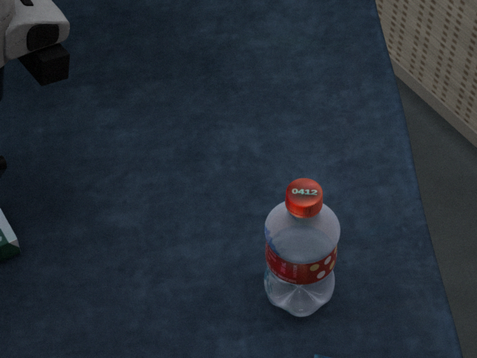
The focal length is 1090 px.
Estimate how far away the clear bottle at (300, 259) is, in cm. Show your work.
True size ~ 6.0 cm
Edges: (265, 257), (335, 261)
Apparent size = sqrt((335 - 265)**2 + (261 - 257)**2) = 70 px
Depth = focal length * true size / apparent size = 1090 * 6.0 / 70 = 93.4 cm
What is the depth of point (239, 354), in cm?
95.7
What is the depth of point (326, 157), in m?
1.090
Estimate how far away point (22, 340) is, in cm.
96.9
